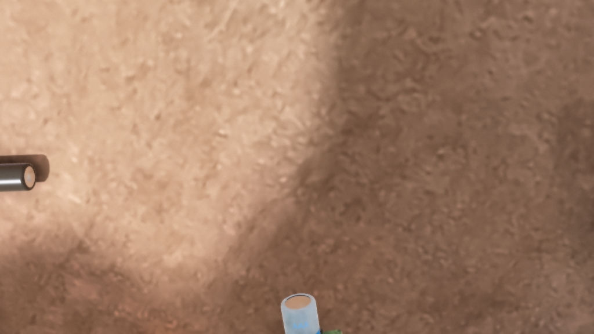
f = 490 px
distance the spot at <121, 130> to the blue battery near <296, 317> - 9.7 centimeters
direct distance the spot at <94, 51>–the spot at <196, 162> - 5.4 centimeters
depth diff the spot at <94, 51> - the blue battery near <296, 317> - 3.6 centimeters
